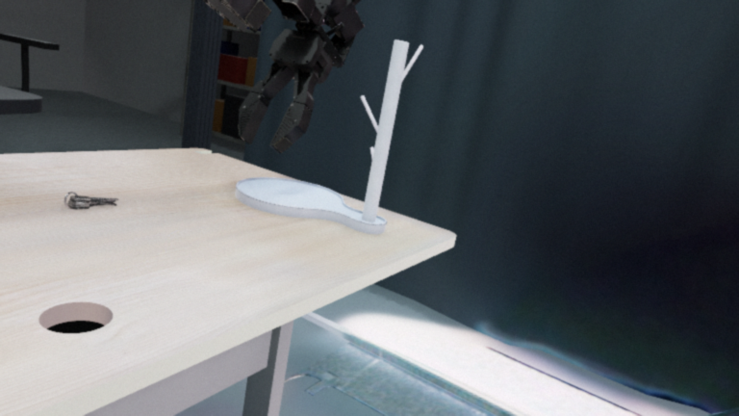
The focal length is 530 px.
point column 270, row 202 distance from lens - 75.8 cm.
point column 321, row 76 depth estimate - 81.3 cm.
range to point column 379, row 162 - 74.3 cm.
lens-to-point column 285, row 344 distance - 91.7 cm.
d(point column 261, row 363, the white stand at column 283, row 190) - 30.1 cm.
the white stand at column 283, row 190 distance from viewpoint - 85.2 cm.
point column 392, row 75 distance from lens - 71.4 cm.
depth at point column 261, row 363 - 90.5 cm.
